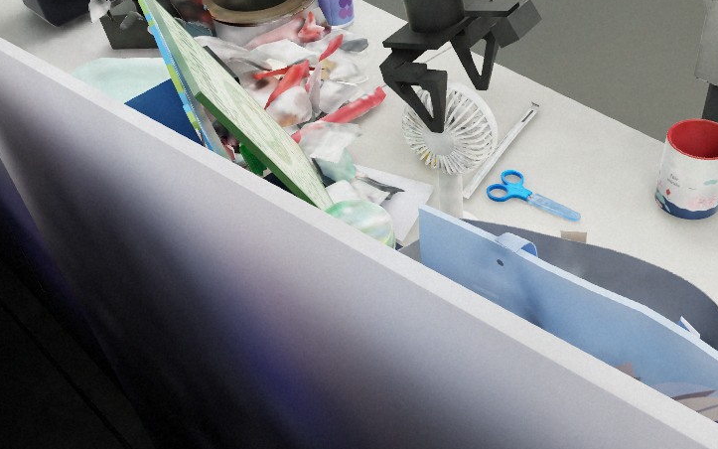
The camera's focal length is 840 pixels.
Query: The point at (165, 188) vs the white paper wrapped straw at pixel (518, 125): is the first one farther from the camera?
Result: No
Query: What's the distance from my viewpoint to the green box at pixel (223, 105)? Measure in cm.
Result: 83.8
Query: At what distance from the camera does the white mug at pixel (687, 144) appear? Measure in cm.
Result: 102.5
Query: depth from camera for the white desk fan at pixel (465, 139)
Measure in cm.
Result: 90.4
